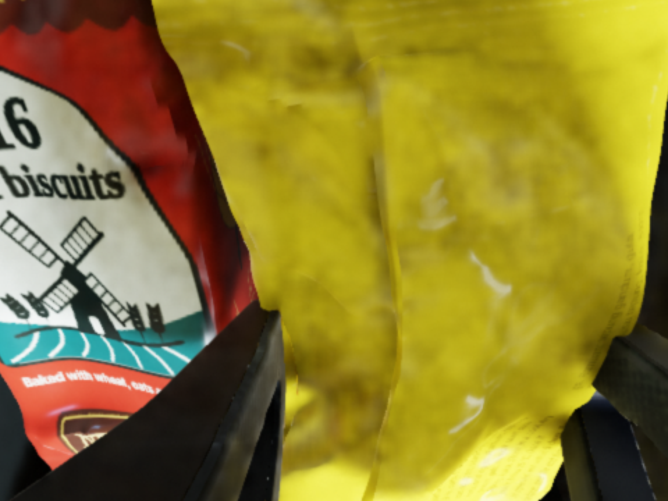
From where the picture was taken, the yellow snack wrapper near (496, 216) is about 2 in away.
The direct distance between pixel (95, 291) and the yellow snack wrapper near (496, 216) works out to 3 in.
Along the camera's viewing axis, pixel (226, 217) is 4 in out.
